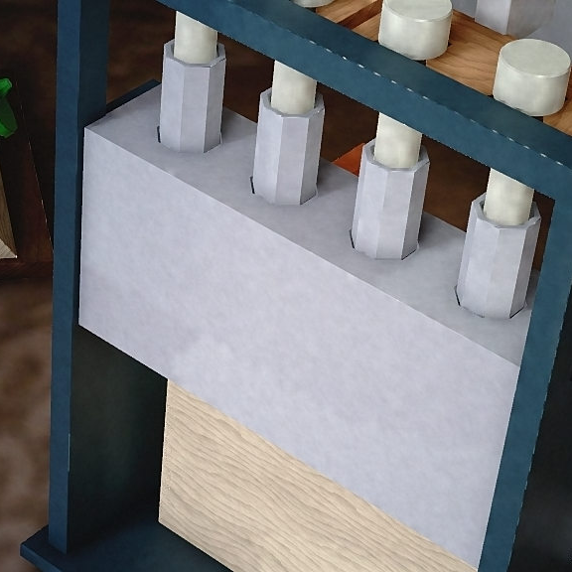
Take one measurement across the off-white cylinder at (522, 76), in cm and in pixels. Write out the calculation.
Real size ≈ 2.4 cm
Edge pixels: (496, 71), (567, 86)
Apparent size = sqrt((567 - 496)^2 + (86 - 71)^2) = 73 px
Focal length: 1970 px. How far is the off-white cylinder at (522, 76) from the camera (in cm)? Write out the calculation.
Distance = focal length * real size / apparent size = 1970 * 2.4 / 73 = 64.8 cm
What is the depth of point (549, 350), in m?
0.662
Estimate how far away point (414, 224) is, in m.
0.721
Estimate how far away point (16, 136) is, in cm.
117.7
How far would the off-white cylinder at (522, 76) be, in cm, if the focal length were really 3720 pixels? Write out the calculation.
Distance = focal length * real size / apparent size = 3720 * 2.4 / 73 = 122.3 cm
